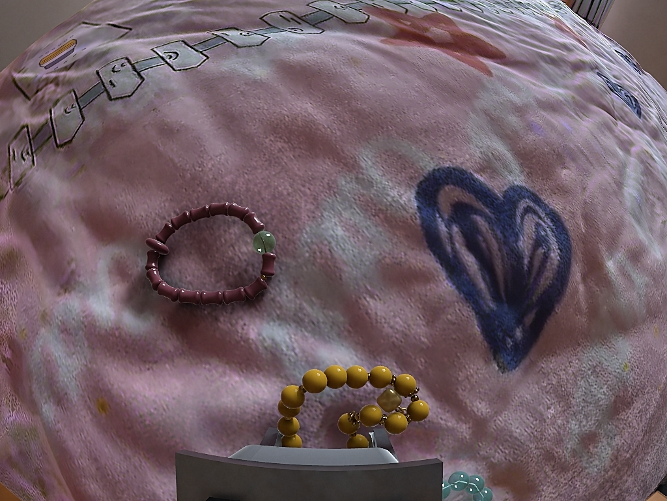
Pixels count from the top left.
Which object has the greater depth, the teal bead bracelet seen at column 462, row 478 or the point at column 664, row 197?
Looks like the point at column 664, row 197.

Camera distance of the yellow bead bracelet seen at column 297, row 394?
Around 9.0 centimetres.

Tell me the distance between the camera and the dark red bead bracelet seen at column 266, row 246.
14.3 centimetres.

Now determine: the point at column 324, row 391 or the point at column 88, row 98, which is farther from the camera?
Farther: the point at column 88, row 98

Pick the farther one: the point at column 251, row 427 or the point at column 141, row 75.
The point at column 141, row 75, by depth.

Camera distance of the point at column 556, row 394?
Somewhere near 13.4 centimetres.

